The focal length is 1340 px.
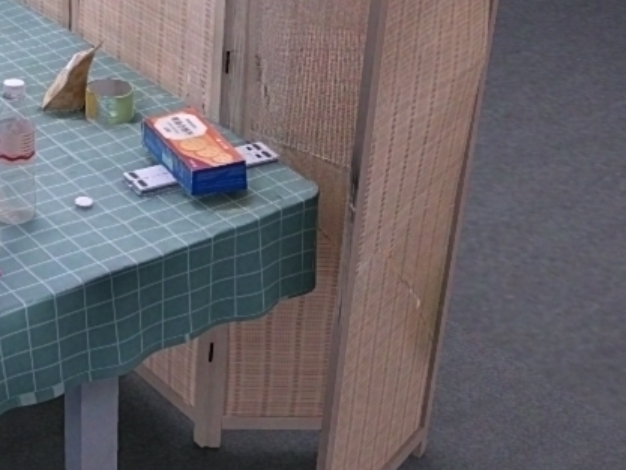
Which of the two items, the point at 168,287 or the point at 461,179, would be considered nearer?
the point at 168,287

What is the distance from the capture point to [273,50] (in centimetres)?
233.5

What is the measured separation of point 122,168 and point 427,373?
2.719 ft

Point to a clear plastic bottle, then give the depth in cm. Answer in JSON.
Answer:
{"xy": [12, 201], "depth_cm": 199.4}

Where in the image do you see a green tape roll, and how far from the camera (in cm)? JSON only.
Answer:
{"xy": [107, 92], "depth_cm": 238.1}

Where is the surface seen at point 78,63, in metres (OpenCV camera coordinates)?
(-0.409, -0.299, 2.320)

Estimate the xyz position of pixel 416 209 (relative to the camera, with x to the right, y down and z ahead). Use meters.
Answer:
(0.179, -0.044, 2.330)

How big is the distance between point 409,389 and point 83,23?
967 millimetres

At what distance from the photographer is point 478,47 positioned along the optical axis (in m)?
2.295

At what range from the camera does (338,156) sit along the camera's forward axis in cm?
245.4

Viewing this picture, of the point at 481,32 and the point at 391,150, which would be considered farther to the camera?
the point at 481,32

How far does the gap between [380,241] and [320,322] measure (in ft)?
1.481

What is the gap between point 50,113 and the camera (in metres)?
2.349

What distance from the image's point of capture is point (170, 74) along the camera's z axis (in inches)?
96.82

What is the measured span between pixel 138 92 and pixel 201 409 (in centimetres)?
68.0

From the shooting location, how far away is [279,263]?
2.172 meters

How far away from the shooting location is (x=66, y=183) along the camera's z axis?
7.035ft

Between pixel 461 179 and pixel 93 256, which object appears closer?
pixel 93 256

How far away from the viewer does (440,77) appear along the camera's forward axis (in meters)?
2.202
